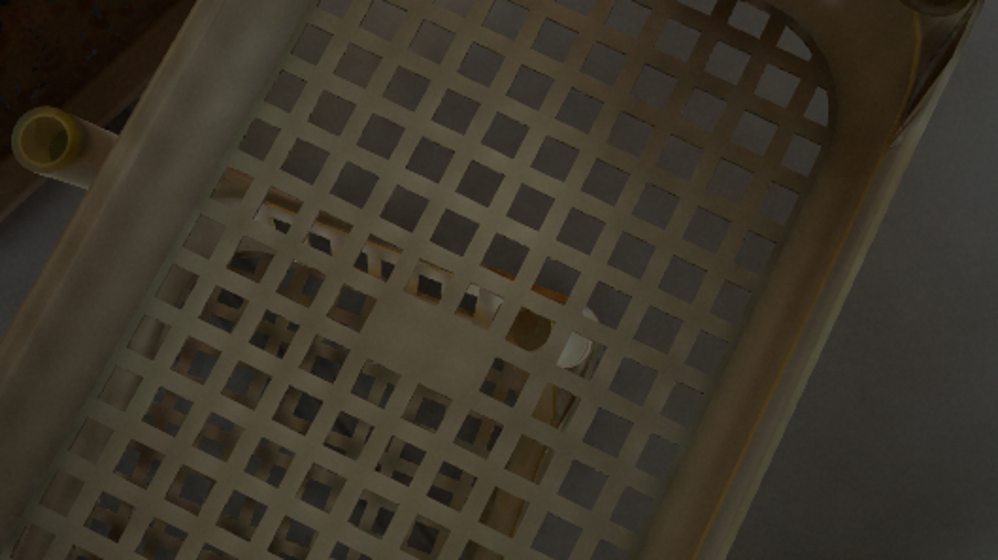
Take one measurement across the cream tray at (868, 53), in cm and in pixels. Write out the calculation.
Actual size ≈ 17.6 cm
Opposite edges: (145, 90), (801, 395)
Size in the image = sqrt((801 - 145)^2 + (395 - 90)^2) = 723 px
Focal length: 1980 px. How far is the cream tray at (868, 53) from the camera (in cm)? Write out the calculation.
Distance = focal length * actual size / size in the image = 1980 * 17.6 / 723 = 48.2 cm
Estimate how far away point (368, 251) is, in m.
0.71
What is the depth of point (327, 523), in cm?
48.2
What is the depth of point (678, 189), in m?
0.51
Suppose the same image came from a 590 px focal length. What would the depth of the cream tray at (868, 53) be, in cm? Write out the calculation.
Distance = focal length * actual size / size in the image = 590 * 17.6 / 723 = 14.4 cm
